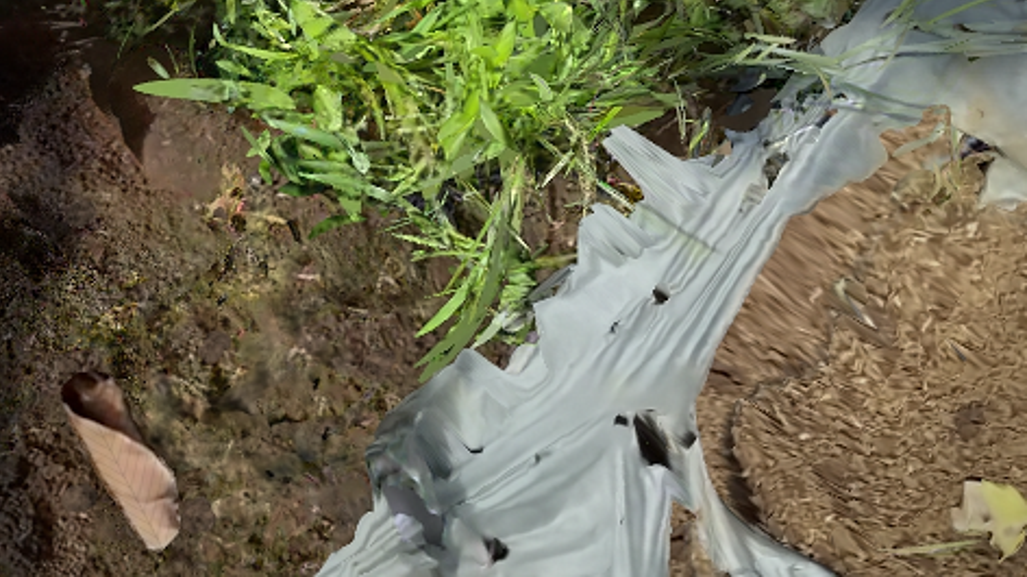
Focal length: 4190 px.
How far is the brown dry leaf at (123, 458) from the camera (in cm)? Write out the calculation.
Physical span ≈ 2.7 cm
Edges: (98, 474), (149, 443)
Span in pixels = √((149 − 98)² + (474 − 443)²) = 60 px
Depth = focal length × physical span / span in pixels = 4190 × 2.7 / 60 = 188.6 cm
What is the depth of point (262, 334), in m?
1.880
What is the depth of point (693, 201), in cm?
187.4
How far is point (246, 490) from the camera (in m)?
1.841
